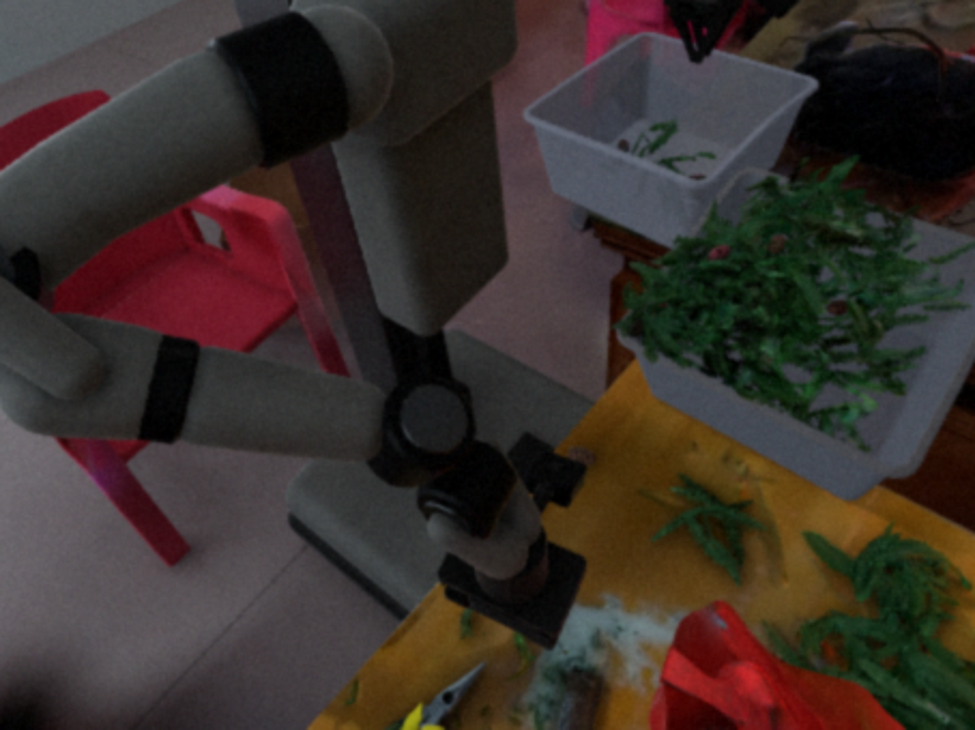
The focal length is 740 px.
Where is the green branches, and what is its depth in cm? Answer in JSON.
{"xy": [769, 215], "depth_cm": 72.8}
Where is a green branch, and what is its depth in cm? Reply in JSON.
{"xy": [718, 512], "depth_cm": 77.7}
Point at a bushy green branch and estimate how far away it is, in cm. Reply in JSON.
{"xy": [903, 587], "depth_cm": 69.2}
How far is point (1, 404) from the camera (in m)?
0.404
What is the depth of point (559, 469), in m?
0.620
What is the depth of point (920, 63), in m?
1.104
